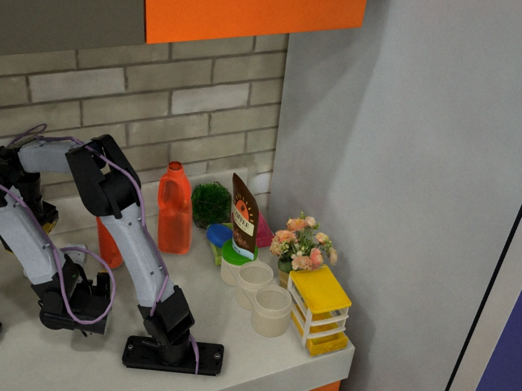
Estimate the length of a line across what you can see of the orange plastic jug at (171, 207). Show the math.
Physical size ≈ 8.1 cm
Edges: (159, 207), (192, 207)
Apparent size = 192 - 159 = 33 px
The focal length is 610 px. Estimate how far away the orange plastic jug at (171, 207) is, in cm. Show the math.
Depth = focal length * physical size / apparent size = 610 * 8.1 / 33 = 149.7 cm
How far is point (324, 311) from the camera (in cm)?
123.8
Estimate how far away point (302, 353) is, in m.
1.293
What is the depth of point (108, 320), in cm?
119.8
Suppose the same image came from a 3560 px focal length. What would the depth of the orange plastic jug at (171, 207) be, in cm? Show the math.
Depth = focal length * physical size / apparent size = 3560 * 8.1 / 33 = 873.8 cm
